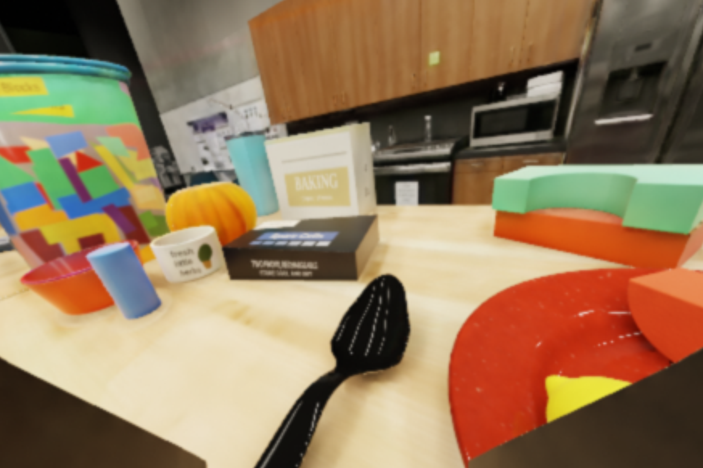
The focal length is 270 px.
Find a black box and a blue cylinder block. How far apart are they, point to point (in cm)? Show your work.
Black box: pixel (266, 245), depth ≈ 31.3 cm
Blue cylinder block: pixel (135, 301), depth ≈ 28.6 cm
Offset across the image ≈ 14.7 cm
Depth offset = 31.3 − 28.6 = 2.7 cm
Straight-line distance = √(offset across the image² + depth offset²) = √(14.7² + 2.7²) = 14.9 cm
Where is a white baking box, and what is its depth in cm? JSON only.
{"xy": [335, 163], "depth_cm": 44.0}
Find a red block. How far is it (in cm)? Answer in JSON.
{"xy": [653, 246], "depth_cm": 22.0}
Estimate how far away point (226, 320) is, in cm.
26.2
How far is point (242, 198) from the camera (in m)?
0.436
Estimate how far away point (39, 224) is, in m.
0.386
